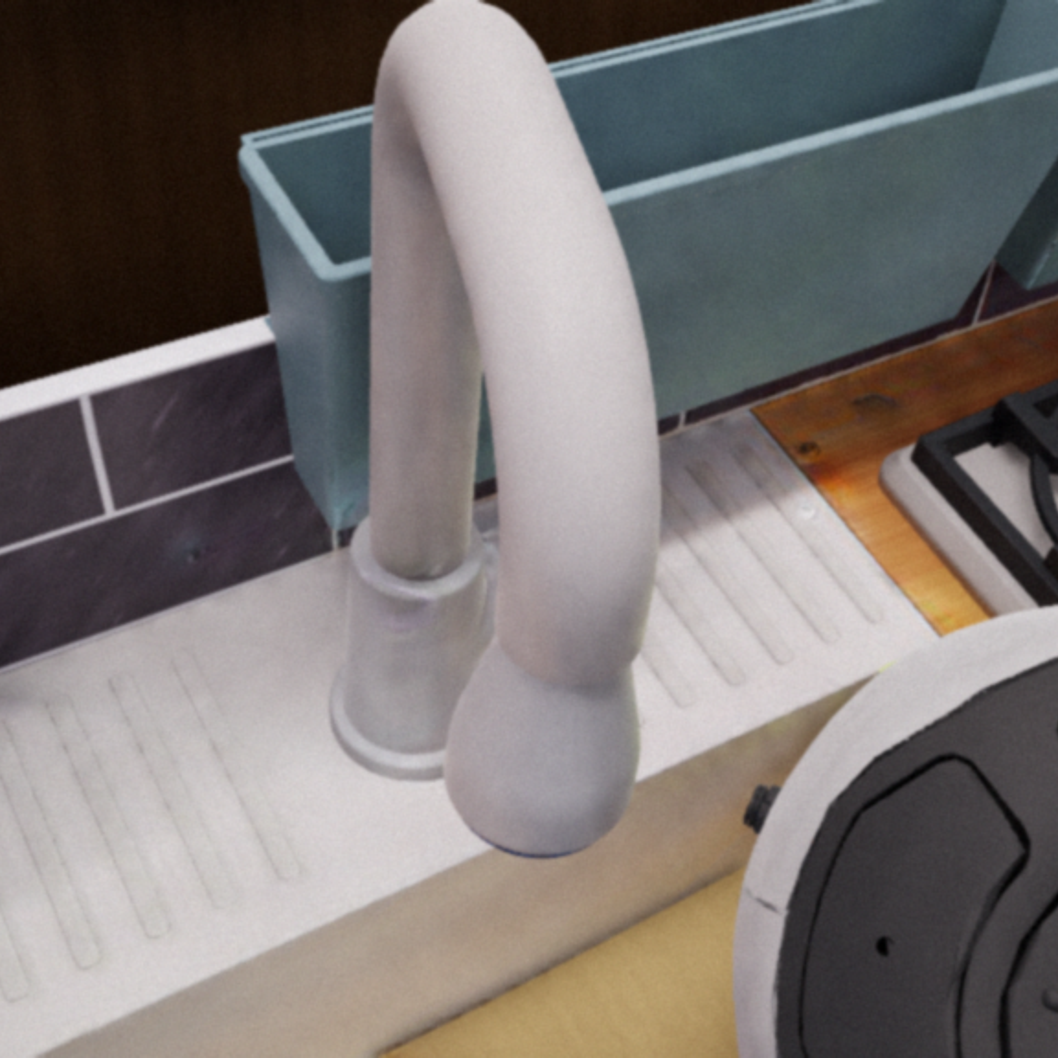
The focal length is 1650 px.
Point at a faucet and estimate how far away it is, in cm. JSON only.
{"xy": [570, 348], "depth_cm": 24.3}
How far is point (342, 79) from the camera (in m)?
0.568
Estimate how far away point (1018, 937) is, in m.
0.142
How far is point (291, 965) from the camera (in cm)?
44.1
